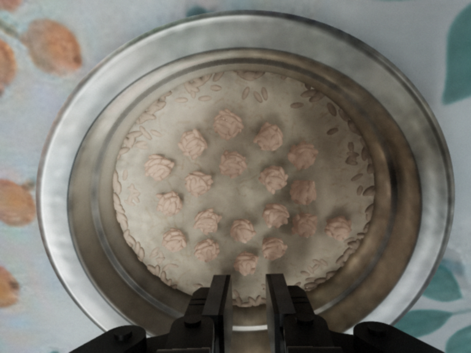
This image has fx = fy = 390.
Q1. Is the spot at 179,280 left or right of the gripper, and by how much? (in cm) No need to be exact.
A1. 3 cm to the left.

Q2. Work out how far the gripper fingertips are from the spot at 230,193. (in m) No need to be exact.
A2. 0.04 m.

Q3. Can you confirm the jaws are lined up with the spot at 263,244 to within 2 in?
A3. Yes.

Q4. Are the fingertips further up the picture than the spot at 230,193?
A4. No.

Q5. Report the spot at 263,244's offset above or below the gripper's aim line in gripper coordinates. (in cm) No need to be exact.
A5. 2 cm up.

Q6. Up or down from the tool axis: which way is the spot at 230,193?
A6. Up.

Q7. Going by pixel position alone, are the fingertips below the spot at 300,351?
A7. No.

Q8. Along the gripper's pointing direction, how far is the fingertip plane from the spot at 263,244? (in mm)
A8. 7 mm.

